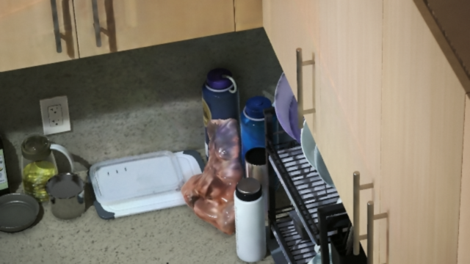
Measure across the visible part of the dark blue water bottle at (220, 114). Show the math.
Physical size ≈ 9.2 cm
Endpoints: (203, 115), (239, 113)
Size in the image = sqrt((239 - 203)^2 + (115 - 113)^2) = 36 px
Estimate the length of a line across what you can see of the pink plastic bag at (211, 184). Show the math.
Physical size ≈ 27.0 cm
Endpoints: (206, 221), (222, 119)
Size in the image = sqrt((222 - 206)^2 + (221 - 119)^2) = 103 px
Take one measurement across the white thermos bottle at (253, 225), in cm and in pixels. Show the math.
Physical size ≈ 7.1 cm
Endpoints: (235, 226), (264, 225)
Size in the image = sqrt((264 - 235)^2 + (226 - 225)^2) = 29 px
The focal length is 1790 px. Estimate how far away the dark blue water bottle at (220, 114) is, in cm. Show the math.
Depth = focal length * physical size / size in the image = 1790 * 9.2 / 36 = 457.4 cm
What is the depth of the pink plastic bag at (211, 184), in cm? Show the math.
Depth = focal length * physical size / size in the image = 1790 * 27.0 / 103 = 469.2 cm
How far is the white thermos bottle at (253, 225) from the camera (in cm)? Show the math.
Depth = focal length * physical size / size in the image = 1790 * 7.1 / 29 = 438.2 cm
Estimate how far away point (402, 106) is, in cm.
307.0
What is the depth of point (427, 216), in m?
3.034
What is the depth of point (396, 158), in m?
3.174
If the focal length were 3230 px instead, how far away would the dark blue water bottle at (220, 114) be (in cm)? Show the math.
Depth = focal length * physical size / size in the image = 3230 * 9.2 / 36 = 825.4 cm
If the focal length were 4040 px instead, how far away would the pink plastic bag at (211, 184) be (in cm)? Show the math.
Depth = focal length * physical size / size in the image = 4040 * 27.0 / 103 = 1059.0 cm
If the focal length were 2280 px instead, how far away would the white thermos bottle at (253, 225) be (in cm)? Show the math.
Depth = focal length * physical size / size in the image = 2280 * 7.1 / 29 = 558.2 cm
